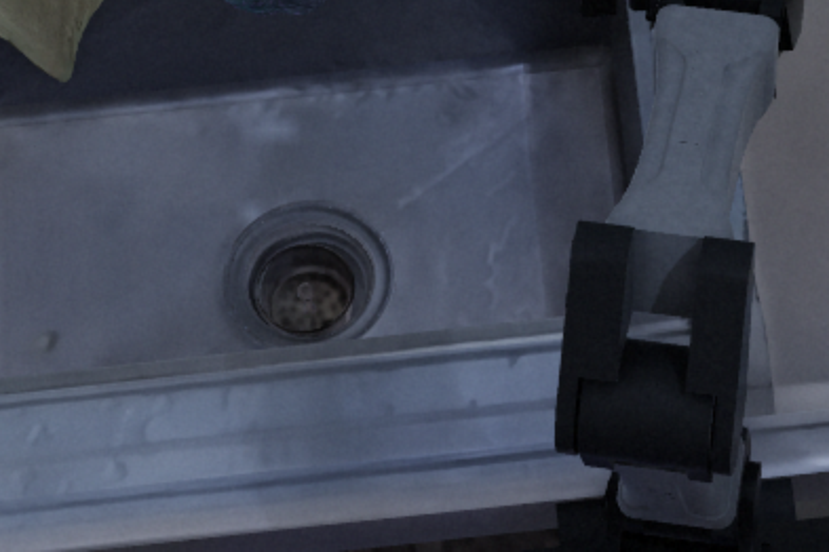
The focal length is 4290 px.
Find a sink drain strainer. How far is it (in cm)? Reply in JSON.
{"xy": [290, 287], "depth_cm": 291.8}
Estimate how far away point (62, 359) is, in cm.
283.8
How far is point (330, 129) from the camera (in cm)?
291.9
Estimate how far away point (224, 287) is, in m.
2.87
